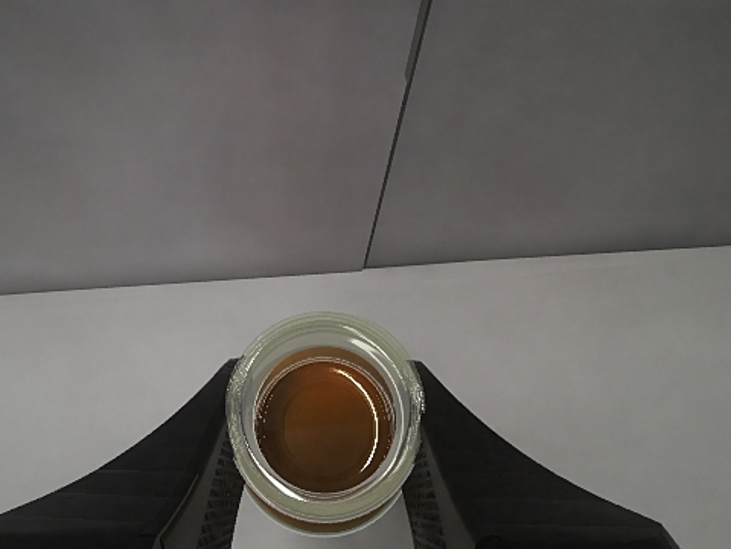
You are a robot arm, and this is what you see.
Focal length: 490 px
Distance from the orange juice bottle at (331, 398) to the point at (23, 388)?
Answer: Roughly 10.6 inches
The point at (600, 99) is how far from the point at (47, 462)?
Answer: Roughly 13.6 inches
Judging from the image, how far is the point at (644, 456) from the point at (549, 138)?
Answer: Roughly 8.2 inches
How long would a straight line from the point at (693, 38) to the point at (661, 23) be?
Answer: Roughly 0.7 inches
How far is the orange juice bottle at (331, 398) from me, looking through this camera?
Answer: Roughly 5.1 inches
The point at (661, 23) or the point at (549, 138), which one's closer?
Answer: The point at (661, 23)
